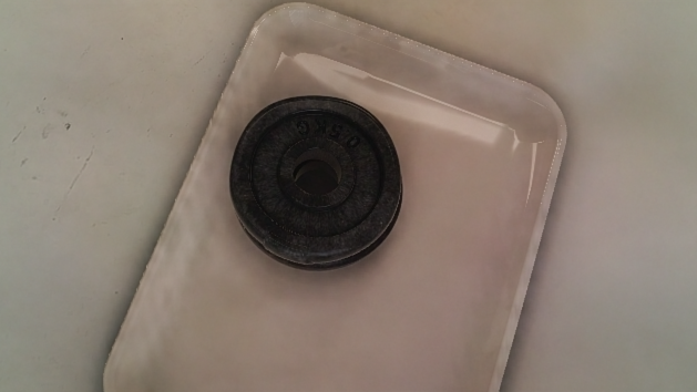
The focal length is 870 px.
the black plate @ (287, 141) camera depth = 46.9 cm
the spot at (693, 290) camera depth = 50.3 cm
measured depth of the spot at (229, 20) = 52.2 cm
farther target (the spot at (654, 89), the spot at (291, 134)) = The spot at (654, 89)
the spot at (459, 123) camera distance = 51.4 cm
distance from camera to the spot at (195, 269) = 46.8 cm
